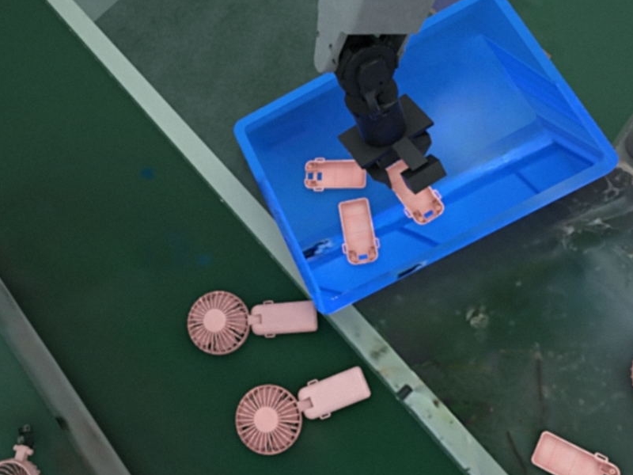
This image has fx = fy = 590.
1. How far is the pink fan @ 276,317 from where the picture was taken? (in inches) Round it.
33 inches.
2. Is the distance from the camera to point 159,379 smaller than the distance from the camera to point 11,47? Yes or no?
Yes.
3. Can you measure point 522,181 to the pink cover @ 335,172? (in inches) Round it.
10 inches.
4. So how far away from us is the pink cover @ 335,172 in this picture? (in inches) Round it.
35 inches.
5. What depth does the camera see point 17,43 at? (in inches) Round it.
41 inches.
6. From this vantage point, how far off is point 318,31? (in inches) Round it.
24 inches.
7. In this image, is point 235,448 over 20 inches away from the camera? Yes or no?
Yes.
